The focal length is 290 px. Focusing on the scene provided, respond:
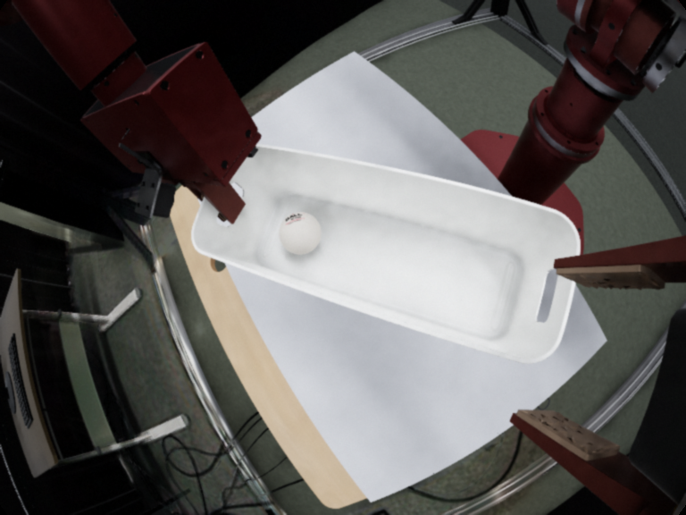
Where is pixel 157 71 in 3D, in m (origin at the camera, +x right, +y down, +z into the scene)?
(-0.097, -0.098, 0.109)

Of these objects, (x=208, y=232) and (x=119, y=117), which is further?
(x=208, y=232)

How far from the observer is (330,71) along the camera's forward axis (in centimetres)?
57.8

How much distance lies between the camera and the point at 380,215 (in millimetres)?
276

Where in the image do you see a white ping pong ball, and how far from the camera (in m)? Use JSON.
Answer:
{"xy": [296, 237], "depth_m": 0.253}

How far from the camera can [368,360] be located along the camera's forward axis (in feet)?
1.440

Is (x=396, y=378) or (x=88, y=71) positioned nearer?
(x=88, y=71)

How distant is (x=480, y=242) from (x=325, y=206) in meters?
0.155

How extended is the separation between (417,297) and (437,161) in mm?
320

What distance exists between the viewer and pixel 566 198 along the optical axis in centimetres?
75.1

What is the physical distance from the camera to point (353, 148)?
1.704ft

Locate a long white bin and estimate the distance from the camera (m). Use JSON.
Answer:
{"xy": [445, 258], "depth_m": 0.252}

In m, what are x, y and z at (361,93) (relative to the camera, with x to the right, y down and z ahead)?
(0.038, -0.343, 0.544)

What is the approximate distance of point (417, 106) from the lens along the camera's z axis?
50.8 cm

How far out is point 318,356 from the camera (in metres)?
0.458

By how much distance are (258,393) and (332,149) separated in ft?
1.581

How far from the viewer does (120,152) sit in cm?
17.6

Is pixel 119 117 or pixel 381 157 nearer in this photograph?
pixel 119 117

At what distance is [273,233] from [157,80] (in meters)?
0.212
